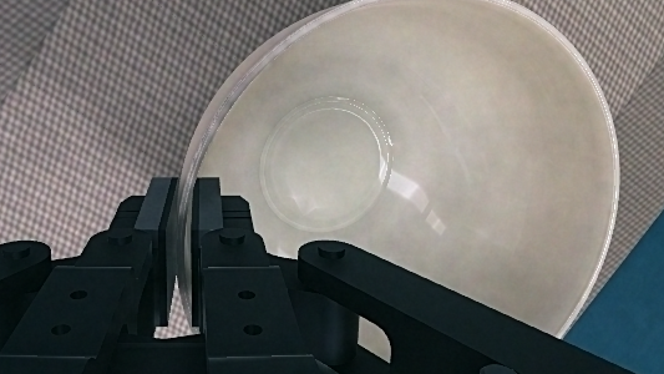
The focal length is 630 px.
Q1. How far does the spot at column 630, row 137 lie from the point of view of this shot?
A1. Around 28.2 centimeters.

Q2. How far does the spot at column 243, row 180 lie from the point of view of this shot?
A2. Around 19.7 centimeters.

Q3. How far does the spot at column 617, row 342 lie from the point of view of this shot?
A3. Around 32.0 centimeters.

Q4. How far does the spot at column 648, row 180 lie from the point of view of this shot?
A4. Around 29.2 centimeters.

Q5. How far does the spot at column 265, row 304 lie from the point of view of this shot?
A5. Around 8.9 centimeters.

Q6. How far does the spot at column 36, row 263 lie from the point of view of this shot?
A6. Around 10.5 centimeters.

